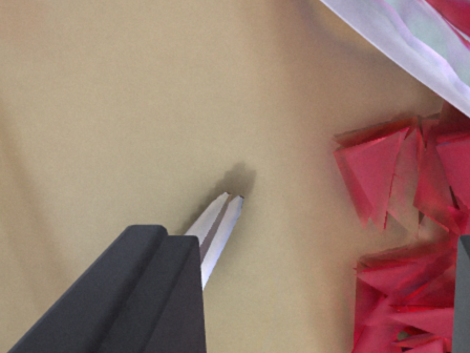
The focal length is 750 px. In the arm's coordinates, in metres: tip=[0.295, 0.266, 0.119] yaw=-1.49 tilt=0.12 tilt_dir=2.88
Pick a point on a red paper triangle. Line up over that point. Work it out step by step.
Red paper triangle: at (370, 163)
Where the gripper would land: (347, 83)
Gap right in the picture ≈ 0.005 m
Gap up in the picture ≈ -0.016 m
Picture right, in the arm's axes = (cos(yaw), sin(yaw)) = (cos(-1.49), sin(-1.49)) = (0.081, -0.997)
Picture up, in the arm's axes = (-sin(yaw), cos(yaw)) = (0.997, 0.081)
Move = gap right × picture right + gap up × picture up = 0.005 × (0.081, -0.997) + (-0.016) × (0.997, 0.081) = (-0.016, -0.006) m
Goal = tip + move = (0.295, 0.266) + (-0.016, -0.006) = (0.279, 0.260) m
Distance to move = √((-0.016)² + (-0.006)²) = 0.017 m
Lined up before moving (within 0.02 m)? 0.017 < 0.02, so yes
